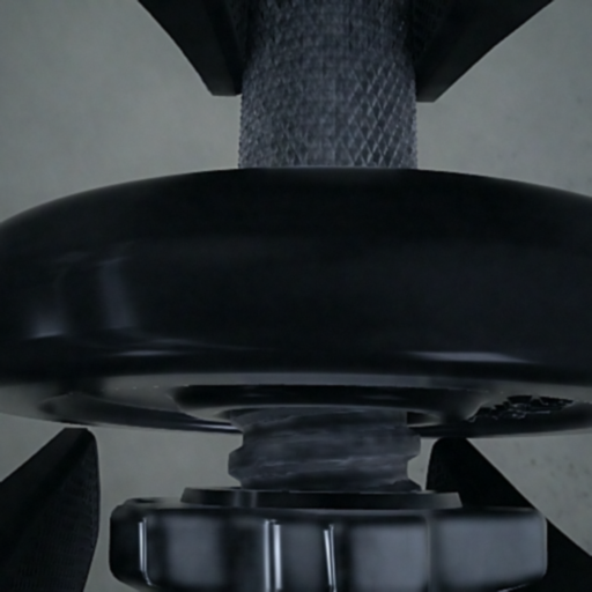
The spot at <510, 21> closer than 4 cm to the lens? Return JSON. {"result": false}
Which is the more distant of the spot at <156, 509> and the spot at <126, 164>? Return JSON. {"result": "spot at <126, 164>"}
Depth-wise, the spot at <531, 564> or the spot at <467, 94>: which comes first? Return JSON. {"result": "spot at <531, 564>"}
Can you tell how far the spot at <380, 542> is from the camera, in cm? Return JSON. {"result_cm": 6.4}
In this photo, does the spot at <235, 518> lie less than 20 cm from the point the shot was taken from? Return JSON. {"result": true}
